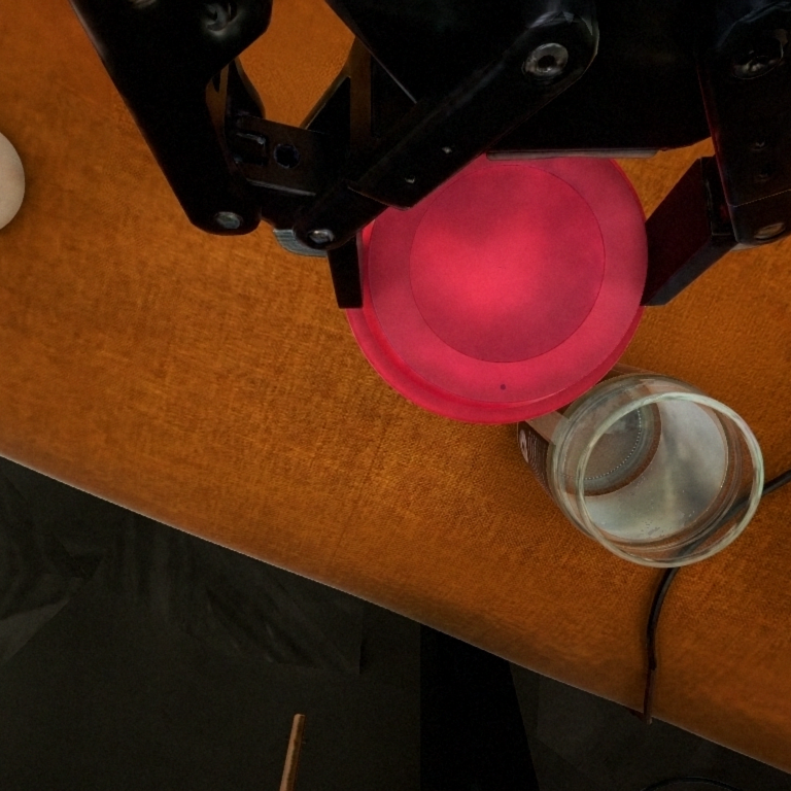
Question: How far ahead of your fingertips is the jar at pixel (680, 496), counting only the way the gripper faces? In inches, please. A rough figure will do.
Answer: 5 in

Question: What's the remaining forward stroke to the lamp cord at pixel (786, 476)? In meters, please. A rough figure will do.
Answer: 0.16 m

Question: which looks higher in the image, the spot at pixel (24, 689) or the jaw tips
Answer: The jaw tips

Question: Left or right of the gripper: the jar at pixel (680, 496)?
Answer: Right

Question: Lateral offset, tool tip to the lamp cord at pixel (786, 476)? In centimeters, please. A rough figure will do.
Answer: 20 cm to the right

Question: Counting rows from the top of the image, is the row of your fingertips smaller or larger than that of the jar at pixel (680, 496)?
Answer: Smaller

